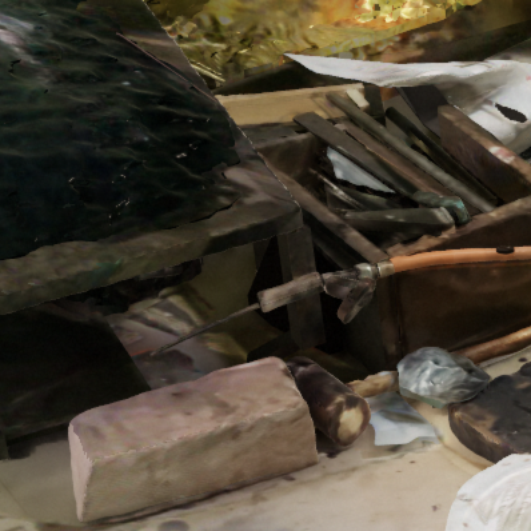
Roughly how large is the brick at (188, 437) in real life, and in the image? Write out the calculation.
Actual size ≈ 25.5 cm
Opposite edges: (70, 467), (307, 407)
Apparent size = sqrt((307 - 70)^2 + (467 - 407)^2) = 244 px
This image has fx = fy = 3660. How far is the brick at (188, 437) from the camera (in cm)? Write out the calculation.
Distance = focal length * actual size / apparent size = 3660 * 25.5 / 244 = 382.5 cm
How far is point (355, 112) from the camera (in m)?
4.199
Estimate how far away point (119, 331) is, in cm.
415.1
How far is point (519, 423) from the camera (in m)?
3.876
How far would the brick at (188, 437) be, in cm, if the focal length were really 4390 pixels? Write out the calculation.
Distance = focal length * actual size / apparent size = 4390 * 25.5 / 244 = 458.8 cm
